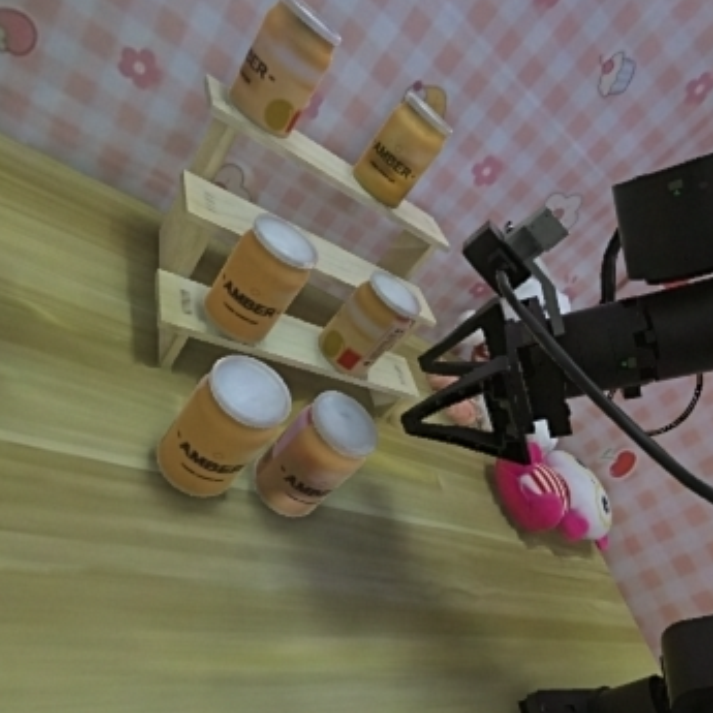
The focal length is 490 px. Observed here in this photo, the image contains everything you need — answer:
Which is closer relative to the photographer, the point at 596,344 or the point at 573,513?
the point at 596,344

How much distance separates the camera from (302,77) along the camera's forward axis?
1.420 ft

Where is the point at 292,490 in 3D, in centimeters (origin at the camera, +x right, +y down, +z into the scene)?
(-5.2, 10.7, 37.0)

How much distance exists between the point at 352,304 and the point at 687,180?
274 mm

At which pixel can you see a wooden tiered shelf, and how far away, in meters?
(182,230), 0.469 meters

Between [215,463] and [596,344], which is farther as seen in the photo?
[215,463]

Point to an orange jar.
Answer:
(352, 352)

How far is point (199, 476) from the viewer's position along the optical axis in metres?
0.336

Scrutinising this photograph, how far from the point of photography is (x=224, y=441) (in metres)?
0.315

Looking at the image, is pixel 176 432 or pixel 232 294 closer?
pixel 176 432

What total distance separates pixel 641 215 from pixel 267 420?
253 millimetres

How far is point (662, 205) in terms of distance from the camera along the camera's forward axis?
278 millimetres

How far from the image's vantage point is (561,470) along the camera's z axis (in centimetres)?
63.2

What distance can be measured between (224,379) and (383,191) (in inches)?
11.79

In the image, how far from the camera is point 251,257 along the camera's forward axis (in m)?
0.386

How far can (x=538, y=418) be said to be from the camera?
0.302m

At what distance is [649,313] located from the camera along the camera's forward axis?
0.299 meters

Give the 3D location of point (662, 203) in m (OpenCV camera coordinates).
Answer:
(0.165, -0.081, 0.278)

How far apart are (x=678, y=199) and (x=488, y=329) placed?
0.151 meters
